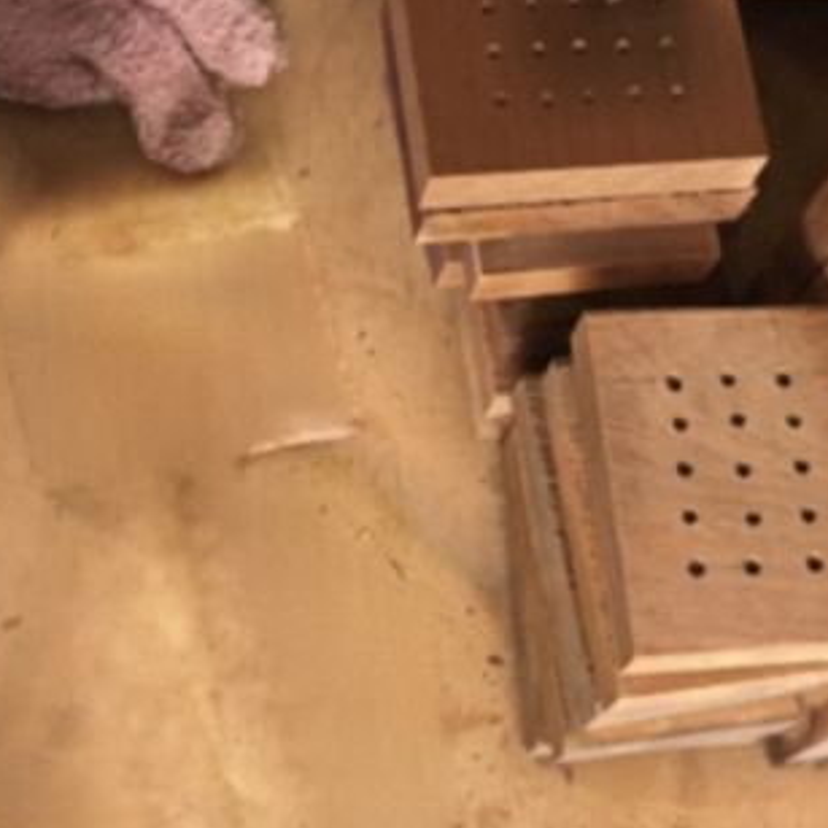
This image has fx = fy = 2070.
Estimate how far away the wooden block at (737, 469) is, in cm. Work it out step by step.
Physical span: about 8.8 cm
Edge pixels: (715, 308), (764, 663)
Span in the image = sqrt((764 - 715)^2 + (663 - 308)^2) = 358 px
Depth = focal length * physical span / span in the image = 2070 * 8.8 / 358 = 50.9 cm
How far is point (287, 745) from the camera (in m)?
0.57
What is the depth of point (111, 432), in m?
0.60
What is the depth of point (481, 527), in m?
0.61
